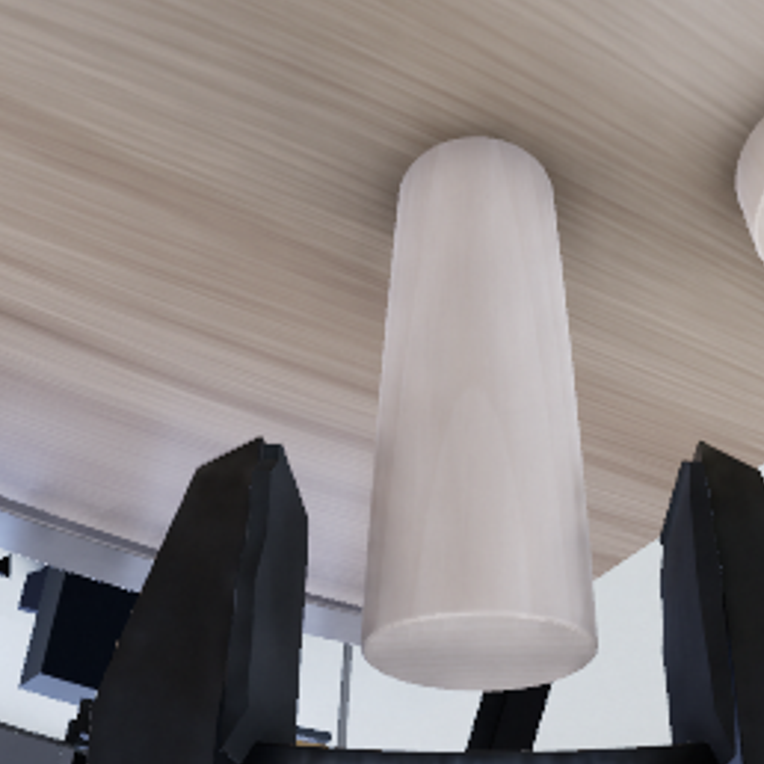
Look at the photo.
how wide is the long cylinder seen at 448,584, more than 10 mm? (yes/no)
yes
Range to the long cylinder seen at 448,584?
90 mm
